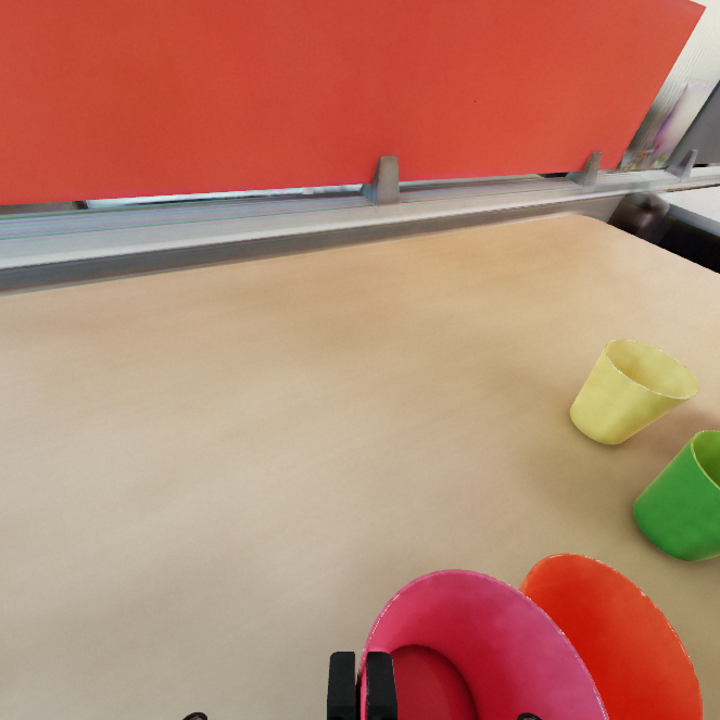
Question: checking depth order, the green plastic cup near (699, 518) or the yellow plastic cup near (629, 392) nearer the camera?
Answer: The green plastic cup

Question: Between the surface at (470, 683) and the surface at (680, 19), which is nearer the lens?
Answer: The surface at (470, 683)

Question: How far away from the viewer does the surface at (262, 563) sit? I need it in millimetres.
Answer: 236 millimeters

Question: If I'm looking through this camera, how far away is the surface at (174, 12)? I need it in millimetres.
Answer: 369 millimeters

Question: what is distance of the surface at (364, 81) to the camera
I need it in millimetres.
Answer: 507 millimeters

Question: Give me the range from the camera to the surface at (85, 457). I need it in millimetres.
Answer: 271 millimeters

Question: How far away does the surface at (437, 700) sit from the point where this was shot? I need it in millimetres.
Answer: 163 millimeters

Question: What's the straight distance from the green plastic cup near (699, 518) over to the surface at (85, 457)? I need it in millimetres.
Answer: 441 millimeters

